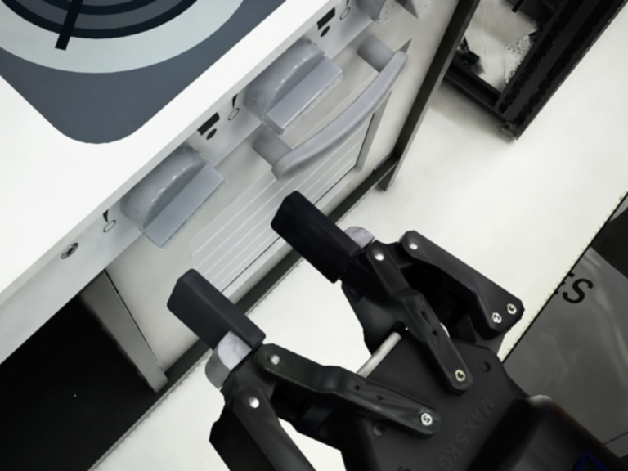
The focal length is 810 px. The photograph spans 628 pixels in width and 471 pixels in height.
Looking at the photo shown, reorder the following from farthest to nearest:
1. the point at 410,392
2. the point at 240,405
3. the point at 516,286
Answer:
the point at 516,286
the point at 410,392
the point at 240,405

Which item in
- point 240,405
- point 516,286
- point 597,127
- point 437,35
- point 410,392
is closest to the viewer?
point 240,405

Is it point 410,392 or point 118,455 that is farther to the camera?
point 118,455

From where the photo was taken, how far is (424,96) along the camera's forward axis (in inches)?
25.36

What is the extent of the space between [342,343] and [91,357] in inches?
9.43

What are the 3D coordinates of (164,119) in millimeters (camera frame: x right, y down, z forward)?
(-50, -39, 271)

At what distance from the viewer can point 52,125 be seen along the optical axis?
10.49 inches

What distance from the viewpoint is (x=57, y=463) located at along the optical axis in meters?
0.649

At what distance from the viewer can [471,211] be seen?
2.748 ft

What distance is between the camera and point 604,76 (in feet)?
2.958

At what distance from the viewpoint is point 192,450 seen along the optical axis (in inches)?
29.09

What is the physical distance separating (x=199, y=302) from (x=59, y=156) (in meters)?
0.070

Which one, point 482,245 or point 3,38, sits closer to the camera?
point 3,38

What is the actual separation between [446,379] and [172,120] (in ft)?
0.442

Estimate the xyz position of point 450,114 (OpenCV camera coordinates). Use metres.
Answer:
(0.146, -0.129, 0.870)

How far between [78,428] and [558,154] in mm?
556

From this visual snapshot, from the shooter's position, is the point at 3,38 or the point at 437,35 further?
the point at 437,35

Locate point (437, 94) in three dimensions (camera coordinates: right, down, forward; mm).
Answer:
(133, -152, 877)

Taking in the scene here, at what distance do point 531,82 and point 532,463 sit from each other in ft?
1.853

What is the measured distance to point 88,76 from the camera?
0.273 metres

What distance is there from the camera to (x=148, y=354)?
0.544 meters

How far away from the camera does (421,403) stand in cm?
28.4

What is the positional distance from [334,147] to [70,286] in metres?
0.152
